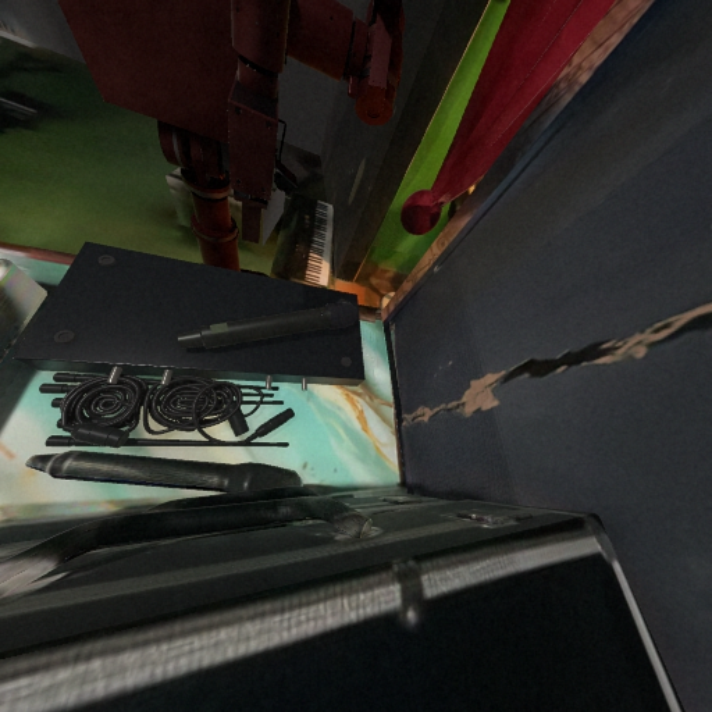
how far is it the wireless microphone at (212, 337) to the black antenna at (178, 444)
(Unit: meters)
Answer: 0.169 meters
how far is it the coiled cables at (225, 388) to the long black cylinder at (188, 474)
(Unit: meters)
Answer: 0.132 meters
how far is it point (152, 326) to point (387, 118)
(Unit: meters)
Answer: 0.657 meters
